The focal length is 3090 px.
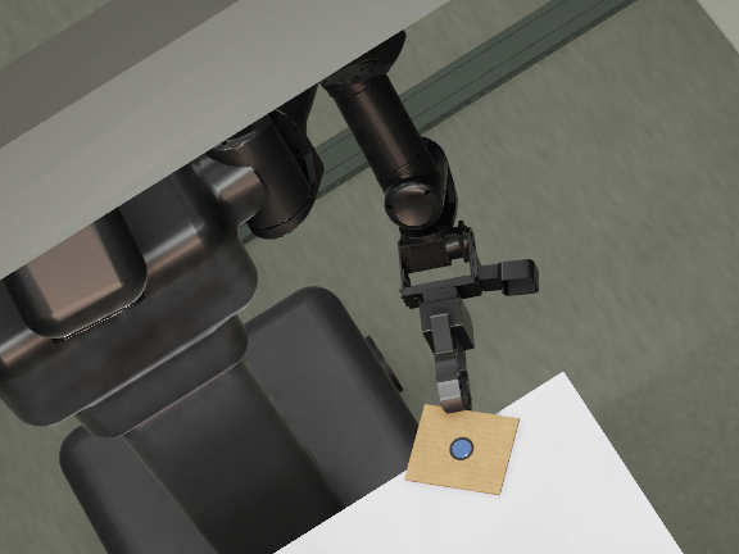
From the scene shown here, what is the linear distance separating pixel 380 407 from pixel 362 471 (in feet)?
0.331

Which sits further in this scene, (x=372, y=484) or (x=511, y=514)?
(x=372, y=484)

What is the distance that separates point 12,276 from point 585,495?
2.735 feet

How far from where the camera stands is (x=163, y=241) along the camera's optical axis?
3493 millimetres

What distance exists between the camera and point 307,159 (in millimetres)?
3626

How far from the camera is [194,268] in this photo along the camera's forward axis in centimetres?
351.4

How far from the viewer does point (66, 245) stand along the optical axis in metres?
3.364

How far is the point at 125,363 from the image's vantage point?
3.612 meters

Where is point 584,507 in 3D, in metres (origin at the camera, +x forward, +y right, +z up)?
(3.803, 0.265, -0.284)

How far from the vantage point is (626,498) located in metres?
3.794

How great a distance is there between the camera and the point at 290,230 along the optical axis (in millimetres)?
3584

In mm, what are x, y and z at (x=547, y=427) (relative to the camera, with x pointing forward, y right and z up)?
(3863, 222, -189)

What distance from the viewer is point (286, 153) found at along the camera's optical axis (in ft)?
11.696

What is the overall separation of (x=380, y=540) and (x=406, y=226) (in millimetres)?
406

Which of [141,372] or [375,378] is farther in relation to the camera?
[375,378]

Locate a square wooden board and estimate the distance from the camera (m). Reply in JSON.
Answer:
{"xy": [441, 441], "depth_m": 3.885}

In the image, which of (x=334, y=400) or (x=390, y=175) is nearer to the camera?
(x=390, y=175)

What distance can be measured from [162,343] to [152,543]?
2.748 feet
